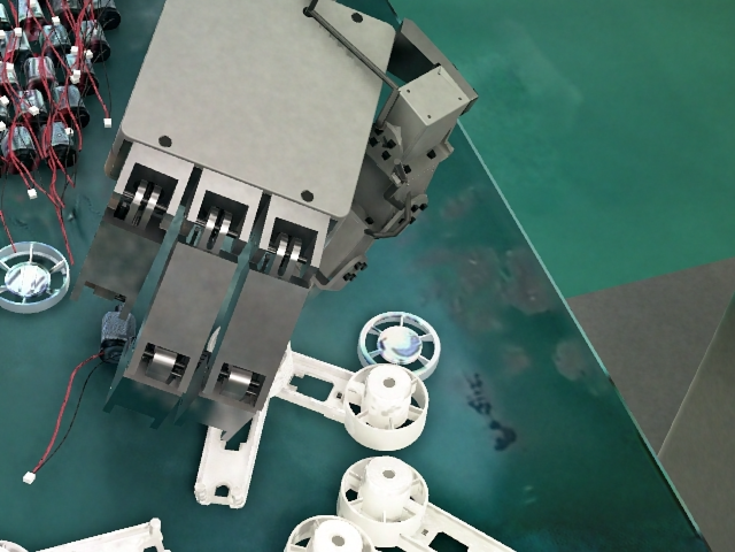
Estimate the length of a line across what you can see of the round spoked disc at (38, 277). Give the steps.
Actual size ≈ 3.2 cm
Edge pixels: (4, 277), (70, 277)
Size in the image = 70 − 4 = 66 px
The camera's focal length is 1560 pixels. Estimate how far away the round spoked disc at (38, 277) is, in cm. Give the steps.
Depth = focal length × actual size / size in the image = 1560 × 3.2 / 66 = 75.6 cm
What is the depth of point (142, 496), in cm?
68.4
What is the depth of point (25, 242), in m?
0.758
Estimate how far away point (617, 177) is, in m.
1.881
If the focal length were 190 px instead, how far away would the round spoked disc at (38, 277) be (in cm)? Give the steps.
Depth = focal length × actual size / size in the image = 190 × 3.2 / 66 = 9.2 cm
